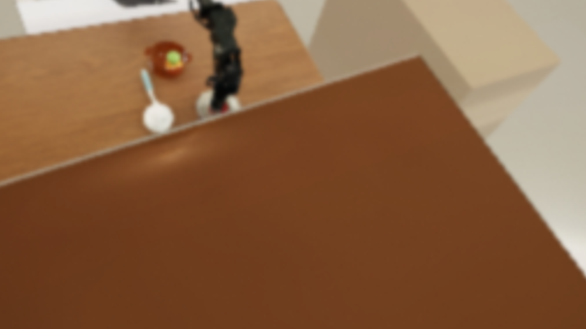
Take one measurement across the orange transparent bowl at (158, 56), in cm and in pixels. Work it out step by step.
Actual size ~ 10.6 cm
Edges: (148, 60), (192, 60)
Apparent size = 192 - 148 = 44 px
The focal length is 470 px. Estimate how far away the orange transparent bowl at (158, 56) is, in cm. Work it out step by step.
Distance from the camera = focal length * actual size / apparent size = 470 * 10.6 / 44 = 113.2 cm
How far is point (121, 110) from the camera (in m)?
1.003
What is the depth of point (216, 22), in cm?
86.7
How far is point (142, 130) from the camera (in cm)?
98.8
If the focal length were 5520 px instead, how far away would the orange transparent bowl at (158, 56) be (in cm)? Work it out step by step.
Distance from the camera = focal length * actual size / apparent size = 5520 * 10.6 / 44 = 1329.8 cm
